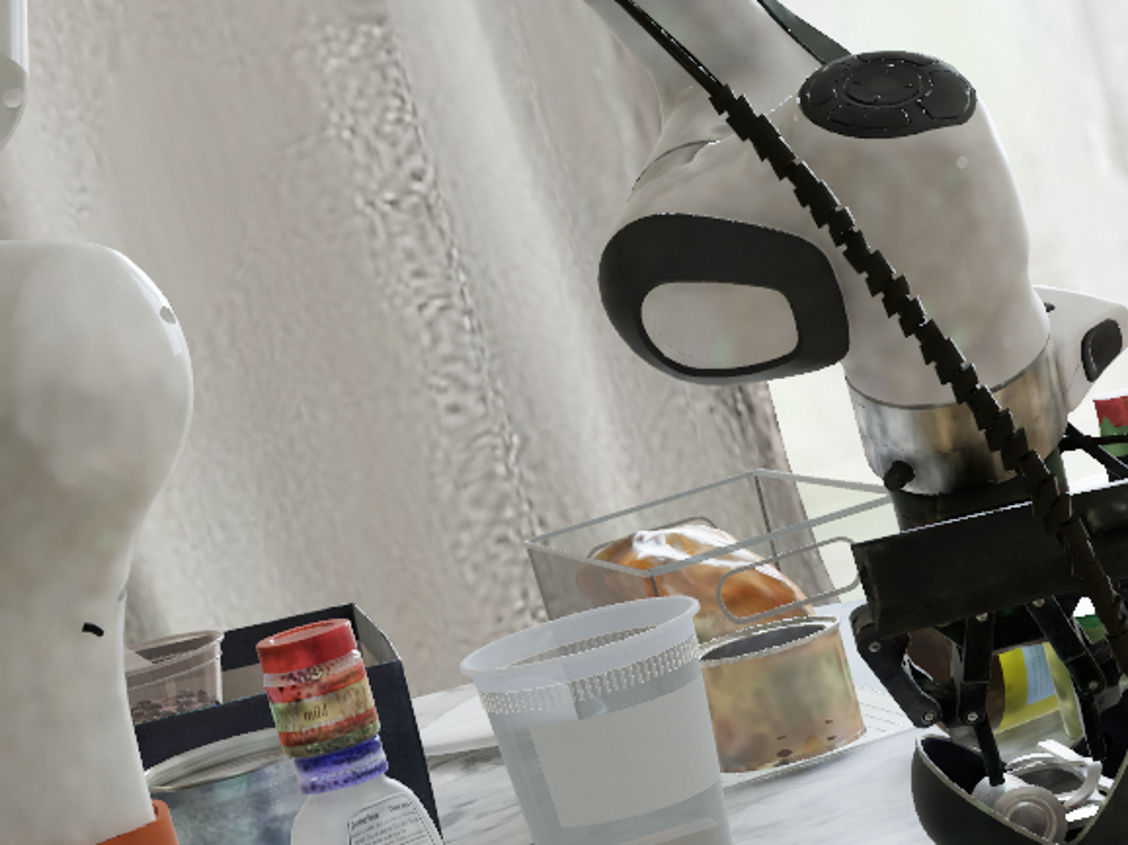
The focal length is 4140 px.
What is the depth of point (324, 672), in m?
1.822
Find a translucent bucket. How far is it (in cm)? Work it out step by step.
Pixel: (563, 709)
Endpoints: (515, 795), (715, 745)
Size in the image = √((715 - 515)² + (795 - 745)²) = 206 px
True size ≈ 9.6 cm
Depth = focal length · true size / size in the image = 4140 · 9.6 / 206 = 192.9 cm
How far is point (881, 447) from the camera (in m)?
1.751
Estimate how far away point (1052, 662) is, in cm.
206.0
